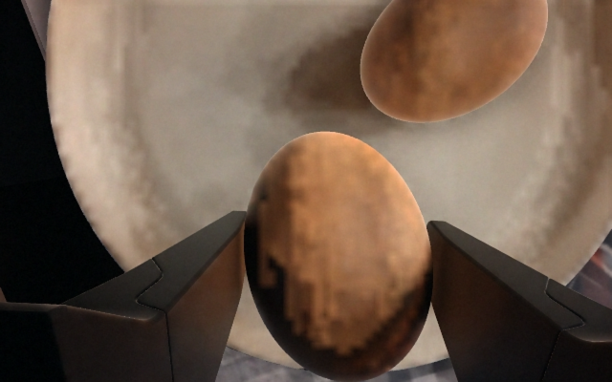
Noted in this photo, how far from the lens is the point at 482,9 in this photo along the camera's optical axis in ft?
0.379

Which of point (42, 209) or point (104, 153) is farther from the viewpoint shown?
point (42, 209)

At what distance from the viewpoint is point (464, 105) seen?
129 mm

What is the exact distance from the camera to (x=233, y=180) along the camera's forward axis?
167 mm

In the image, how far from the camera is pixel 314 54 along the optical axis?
160 mm

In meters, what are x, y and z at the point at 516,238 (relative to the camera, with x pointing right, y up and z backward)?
(0.078, -0.017, -0.162)

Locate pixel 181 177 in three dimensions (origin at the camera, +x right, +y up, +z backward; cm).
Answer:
(-4.7, 0.5, -16.6)

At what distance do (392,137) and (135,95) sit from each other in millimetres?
96

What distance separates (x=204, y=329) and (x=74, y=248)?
30.39 inches

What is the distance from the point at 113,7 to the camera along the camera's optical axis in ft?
0.499

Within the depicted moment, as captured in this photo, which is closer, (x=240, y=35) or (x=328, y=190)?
(x=328, y=190)

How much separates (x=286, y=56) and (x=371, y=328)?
0.108 m

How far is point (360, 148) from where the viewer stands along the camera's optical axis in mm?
95

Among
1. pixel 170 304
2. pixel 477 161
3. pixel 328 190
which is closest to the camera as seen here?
pixel 170 304

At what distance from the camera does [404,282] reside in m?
0.088

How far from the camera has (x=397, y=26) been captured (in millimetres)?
123

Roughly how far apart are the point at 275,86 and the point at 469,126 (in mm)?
73
